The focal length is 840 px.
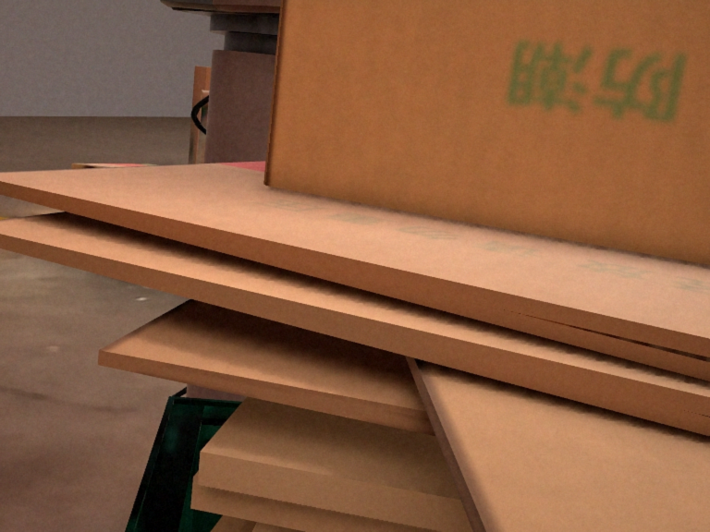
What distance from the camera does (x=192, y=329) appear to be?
193 mm

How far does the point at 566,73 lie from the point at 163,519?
25.2cm

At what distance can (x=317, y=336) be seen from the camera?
0.650 ft

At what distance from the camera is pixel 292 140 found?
0.257m

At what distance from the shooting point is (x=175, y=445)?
1.413 ft

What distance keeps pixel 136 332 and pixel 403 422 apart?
6.4 cm

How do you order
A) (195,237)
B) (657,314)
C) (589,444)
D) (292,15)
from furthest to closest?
(292,15), (195,237), (657,314), (589,444)

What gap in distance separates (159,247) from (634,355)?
0.366 ft

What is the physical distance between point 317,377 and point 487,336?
3.6cm

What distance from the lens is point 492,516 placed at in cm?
10.6

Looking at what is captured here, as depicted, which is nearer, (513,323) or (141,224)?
(513,323)

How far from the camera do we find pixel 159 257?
0.191m

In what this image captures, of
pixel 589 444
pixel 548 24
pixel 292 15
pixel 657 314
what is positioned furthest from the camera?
pixel 292 15

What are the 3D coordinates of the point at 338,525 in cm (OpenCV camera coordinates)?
(-0.3, 5.3, 17.0)

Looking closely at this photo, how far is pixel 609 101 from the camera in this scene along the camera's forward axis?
216 millimetres

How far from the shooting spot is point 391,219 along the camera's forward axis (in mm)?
231

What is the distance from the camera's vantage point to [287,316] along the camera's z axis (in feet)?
0.550

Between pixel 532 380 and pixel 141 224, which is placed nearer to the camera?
pixel 532 380

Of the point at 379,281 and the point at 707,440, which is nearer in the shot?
the point at 707,440

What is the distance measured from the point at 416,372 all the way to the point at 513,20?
0.362ft

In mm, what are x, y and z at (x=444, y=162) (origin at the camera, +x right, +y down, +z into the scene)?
(25, -29, 237)

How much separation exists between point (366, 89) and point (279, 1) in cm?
43.4

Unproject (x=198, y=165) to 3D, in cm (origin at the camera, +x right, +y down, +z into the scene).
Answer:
(-5.6, -3.6, 30.3)
